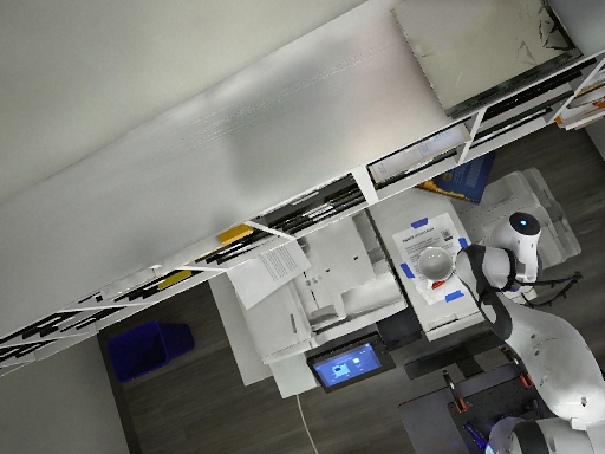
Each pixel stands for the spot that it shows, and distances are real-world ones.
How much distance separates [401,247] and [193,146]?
36.04 inches

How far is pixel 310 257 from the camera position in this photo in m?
1.527

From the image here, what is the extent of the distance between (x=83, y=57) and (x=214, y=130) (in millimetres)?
276

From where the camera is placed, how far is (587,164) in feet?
7.677

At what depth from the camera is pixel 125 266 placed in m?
0.927

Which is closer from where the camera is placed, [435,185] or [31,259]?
[31,259]

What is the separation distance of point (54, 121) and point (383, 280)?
111.2cm

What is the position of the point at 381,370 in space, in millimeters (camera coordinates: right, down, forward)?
(289, 528, 1571)

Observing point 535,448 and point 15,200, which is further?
point 15,200

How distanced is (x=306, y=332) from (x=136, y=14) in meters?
1.094

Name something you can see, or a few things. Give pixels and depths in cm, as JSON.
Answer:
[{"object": "copier", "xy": [306, 304], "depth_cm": 152.4}, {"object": "waste bin", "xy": [168, 349], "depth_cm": 247.4}]

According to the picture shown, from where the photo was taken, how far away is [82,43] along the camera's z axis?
0.693 metres

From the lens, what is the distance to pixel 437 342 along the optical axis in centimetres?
242.8

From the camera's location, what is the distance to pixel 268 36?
852mm

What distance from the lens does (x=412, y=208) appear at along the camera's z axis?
1573mm

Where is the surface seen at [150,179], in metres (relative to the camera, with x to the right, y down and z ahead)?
(-0.334, -0.105, 0.939)

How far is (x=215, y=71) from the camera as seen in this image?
891 mm

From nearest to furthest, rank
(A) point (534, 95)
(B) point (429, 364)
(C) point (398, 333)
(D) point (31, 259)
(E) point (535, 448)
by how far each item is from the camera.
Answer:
(E) point (535, 448), (A) point (534, 95), (D) point (31, 259), (C) point (398, 333), (B) point (429, 364)
